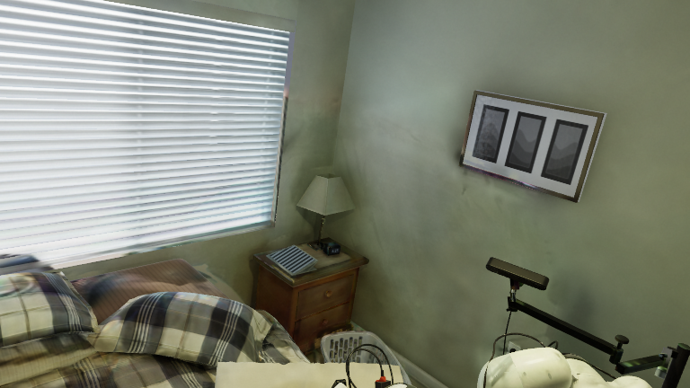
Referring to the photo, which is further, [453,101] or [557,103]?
[453,101]

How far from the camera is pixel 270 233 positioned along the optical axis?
3.169 meters

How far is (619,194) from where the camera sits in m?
2.072

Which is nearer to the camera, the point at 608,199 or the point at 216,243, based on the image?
the point at 608,199

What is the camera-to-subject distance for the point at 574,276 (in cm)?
224.8

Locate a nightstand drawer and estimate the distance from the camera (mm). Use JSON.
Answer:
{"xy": [331, 293], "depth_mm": 2993}

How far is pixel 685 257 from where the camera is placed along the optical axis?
6.305 feet

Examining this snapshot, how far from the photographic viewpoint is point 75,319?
1803mm

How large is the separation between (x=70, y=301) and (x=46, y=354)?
0.768 feet

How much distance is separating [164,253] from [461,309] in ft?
5.688

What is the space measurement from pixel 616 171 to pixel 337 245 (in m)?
1.700

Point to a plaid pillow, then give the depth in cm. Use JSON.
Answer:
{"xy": [46, 304], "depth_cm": 176.8}

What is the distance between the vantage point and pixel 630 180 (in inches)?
80.16

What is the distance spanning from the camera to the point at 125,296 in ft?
7.214

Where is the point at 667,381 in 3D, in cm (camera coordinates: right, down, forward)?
(93.3, 54.3, 135.6)

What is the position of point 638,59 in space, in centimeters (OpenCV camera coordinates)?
(123.2, -56.4, 196.7)

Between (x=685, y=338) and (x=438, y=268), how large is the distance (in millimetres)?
1220

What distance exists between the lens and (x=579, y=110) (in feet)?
6.999

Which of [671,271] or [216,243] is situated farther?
[216,243]
